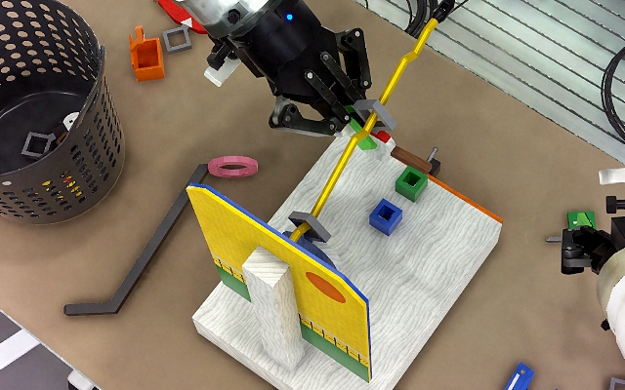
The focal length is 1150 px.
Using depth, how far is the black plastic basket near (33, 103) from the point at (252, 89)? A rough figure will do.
0.3 metres

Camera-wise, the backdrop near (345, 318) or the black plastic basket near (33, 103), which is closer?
the backdrop

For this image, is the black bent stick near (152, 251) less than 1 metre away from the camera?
no

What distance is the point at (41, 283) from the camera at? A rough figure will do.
1.4 metres

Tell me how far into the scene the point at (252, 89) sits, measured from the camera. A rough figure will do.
1.5 metres

